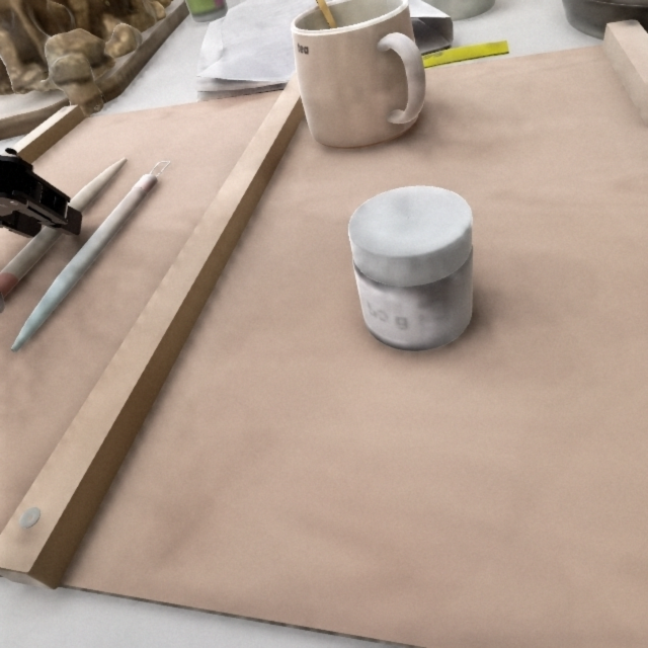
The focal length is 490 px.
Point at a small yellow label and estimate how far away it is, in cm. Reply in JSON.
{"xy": [462, 52], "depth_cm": 45.9}
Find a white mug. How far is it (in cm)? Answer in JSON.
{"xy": [381, 78], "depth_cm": 33.0}
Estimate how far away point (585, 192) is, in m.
0.275
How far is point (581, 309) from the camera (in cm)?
21.7
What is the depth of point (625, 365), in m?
0.193
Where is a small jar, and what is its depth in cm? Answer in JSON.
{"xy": [450, 304], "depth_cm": 20.2}
